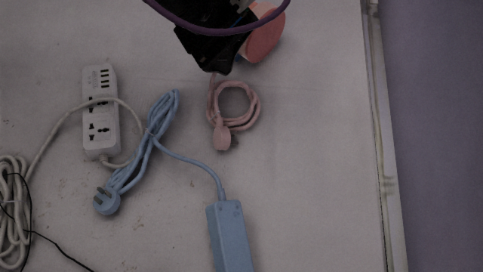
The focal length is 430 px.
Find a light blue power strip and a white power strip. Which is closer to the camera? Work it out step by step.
Light blue power strip: at (229, 217), depth ≈ 56.5 cm
White power strip: at (103, 124), depth ≈ 65.6 cm
Depths: 56.5 < 65.6
Closer: light blue power strip
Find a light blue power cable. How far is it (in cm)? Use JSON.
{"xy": [210, 172], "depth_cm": 59.0}
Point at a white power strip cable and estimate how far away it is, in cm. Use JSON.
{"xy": [59, 125], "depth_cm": 66.9}
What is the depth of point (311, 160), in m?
0.672
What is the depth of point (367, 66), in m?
0.782
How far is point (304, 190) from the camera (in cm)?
64.8
